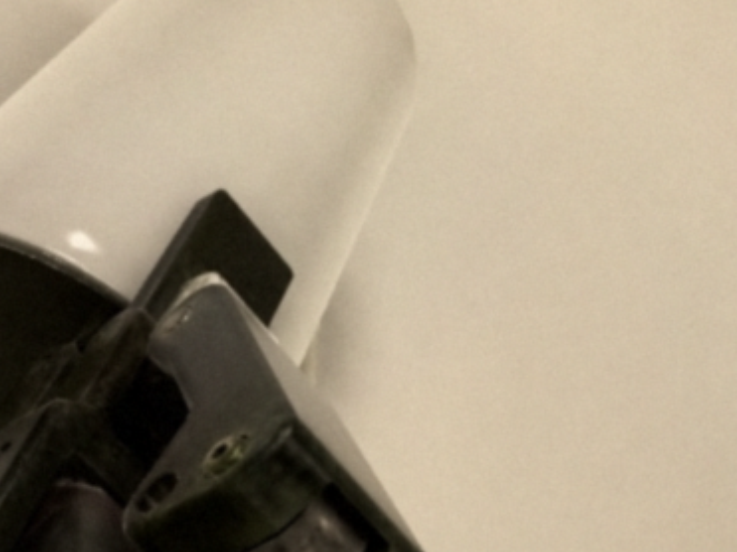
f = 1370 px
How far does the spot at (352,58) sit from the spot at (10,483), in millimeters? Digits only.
148

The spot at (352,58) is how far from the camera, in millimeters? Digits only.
293

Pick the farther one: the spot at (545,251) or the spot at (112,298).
spot at (545,251)

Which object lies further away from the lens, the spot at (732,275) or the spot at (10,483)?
spot at (732,275)

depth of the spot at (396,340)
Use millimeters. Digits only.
372

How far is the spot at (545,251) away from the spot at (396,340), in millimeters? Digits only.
68

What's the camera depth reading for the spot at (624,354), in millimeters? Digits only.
422

